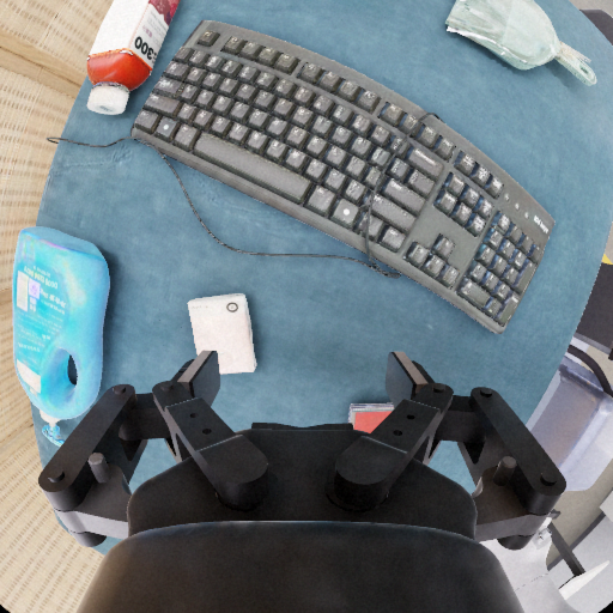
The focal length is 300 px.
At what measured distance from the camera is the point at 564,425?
1.252 ft

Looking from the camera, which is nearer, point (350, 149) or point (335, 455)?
point (335, 455)

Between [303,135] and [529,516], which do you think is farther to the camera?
[303,135]

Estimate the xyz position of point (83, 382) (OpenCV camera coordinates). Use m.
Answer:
(-0.237, 0.081, 0.255)

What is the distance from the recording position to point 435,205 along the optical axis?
0.811 feet

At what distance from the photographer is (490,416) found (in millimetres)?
83

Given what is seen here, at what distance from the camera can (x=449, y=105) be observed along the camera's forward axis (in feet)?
0.777

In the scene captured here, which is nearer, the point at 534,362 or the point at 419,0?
the point at 419,0

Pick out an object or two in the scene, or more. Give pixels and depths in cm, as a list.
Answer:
- black keyboard (325, 178): 24.2 cm
- light green dustpan (507, 35): 18.5 cm
- red juice bottle (117, 55): 17.0 cm
- small rectangular pack (230, 320): 26.3 cm

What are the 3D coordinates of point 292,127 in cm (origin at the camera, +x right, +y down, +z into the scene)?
(-1.2, -15.3, 22.8)

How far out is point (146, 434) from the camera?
9.7 centimetres

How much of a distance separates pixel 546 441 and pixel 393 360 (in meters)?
0.543

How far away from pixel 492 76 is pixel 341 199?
245 mm

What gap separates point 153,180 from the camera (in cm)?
25.5

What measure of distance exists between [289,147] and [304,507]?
0.254 metres

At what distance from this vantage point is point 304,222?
26.1cm

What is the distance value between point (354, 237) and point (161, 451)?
0.349 metres

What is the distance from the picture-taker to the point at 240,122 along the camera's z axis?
22.9 centimetres
